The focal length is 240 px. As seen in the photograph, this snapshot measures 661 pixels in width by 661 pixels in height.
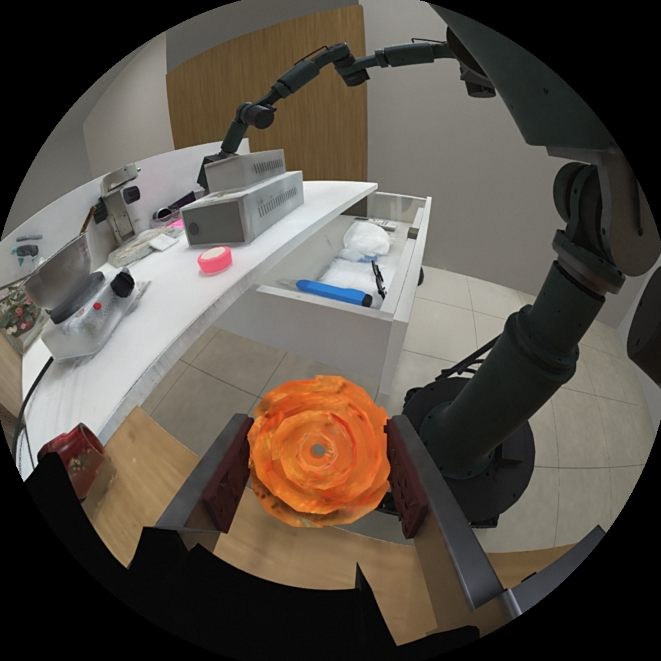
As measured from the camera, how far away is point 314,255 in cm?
57.5

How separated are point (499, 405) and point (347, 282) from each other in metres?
0.378

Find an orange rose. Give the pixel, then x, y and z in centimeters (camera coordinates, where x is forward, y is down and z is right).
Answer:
(352, 417), at (7.8, 3.0, 0.8)

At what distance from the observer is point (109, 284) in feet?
0.644

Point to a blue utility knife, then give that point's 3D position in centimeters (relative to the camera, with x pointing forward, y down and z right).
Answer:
[334, 294], at (42.5, -6.5, 0.6)

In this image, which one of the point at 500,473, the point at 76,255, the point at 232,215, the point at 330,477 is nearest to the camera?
the point at 330,477

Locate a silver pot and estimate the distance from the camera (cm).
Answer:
(69, 274), 13.8 cm

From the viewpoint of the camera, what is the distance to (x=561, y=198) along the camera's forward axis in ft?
0.561

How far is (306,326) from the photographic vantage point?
29.7cm

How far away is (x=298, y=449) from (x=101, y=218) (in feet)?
2.313

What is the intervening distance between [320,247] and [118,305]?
502 millimetres

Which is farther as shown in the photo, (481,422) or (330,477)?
(481,422)

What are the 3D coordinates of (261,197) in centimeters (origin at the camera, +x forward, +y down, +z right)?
(33.1, -21.6, -11.2)

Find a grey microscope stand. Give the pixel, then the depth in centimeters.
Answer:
(110, 212), 36.0 centimeters

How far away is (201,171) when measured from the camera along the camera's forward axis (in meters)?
0.424

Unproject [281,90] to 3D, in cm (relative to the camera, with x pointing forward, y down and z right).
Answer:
(32.9, -54.8, -11.3)

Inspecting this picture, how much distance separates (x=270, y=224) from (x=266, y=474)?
40.0 centimetres

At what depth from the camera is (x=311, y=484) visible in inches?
2.42

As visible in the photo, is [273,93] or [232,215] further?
[273,93]

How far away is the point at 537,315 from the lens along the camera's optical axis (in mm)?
250

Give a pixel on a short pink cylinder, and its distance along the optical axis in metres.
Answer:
(217,261), 0.263 metres

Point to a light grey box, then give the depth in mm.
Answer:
(255, 184), 362 mm

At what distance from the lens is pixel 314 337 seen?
0.306 m
